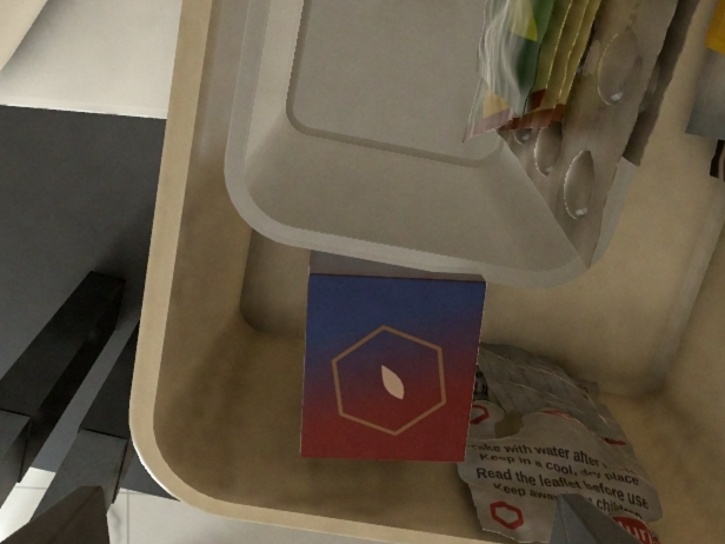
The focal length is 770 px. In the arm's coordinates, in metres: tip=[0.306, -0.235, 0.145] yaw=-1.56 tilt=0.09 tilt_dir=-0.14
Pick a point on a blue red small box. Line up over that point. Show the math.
Blue red small box: at (363, 353)
Where the gripper would land: (333, 336)
Error right in the image ≈ 0.006 m
Error up in the image ≈ -0.004 m
Image right, in the arm's axes = (cos(yaw), sin(yaw)) = (cos(-1.56), sin(-1.56)) = (0.011, -1.000)
Image up, in the arm's axes = (-sin(yaw), cos(yaw)) = (1.000, 0.011)
Move = error right × image right + error up × image up = 0.006 × (0.011, -1.000) + (-0.004) × (1.000, 0.011) = (-0.004, -0.006) m
Target = tip + move = (0.306, -0.235) + (-0.004, -0.006) = (0.302, -0.241) m
Length of the move = √((-0.004)² + (-0.006)²) = 0.007 m
Lined up before the move (within 0.02 m)? 0.007 < 0.02, so yes
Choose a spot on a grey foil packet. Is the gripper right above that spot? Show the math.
Grey foil packet: at (539, 387)
Where the gripper would land: (333, 336)
Error right in the image ≈ 0.067 m
Error up in the image ≈ -0.052 m
Image right, in the arm's axes = (cos(yaw), sin(yaw)) = (cos(-1.56), sin(-1.56)) = (0.011, -1.000)
Image up, in the arm's axes = (-sin(yaw), cos(yaw)) = (1.000, 0.011)
Move = error right × image right + error up × image up = 0.067 × (0.011, -1.000) + (-0.052) × (1.000, 0.011) = (-0.051, -0.068) m
Target = tip + move = (0.306, -0.235) + (-0.051, -0.068) = (0.255, -0.303) m
Length of the move = √((-0.051)² + (-0.068)²) = 0.085 m
Lined up (within 0.02 m)? 0.085 ≥ 0.02, so no
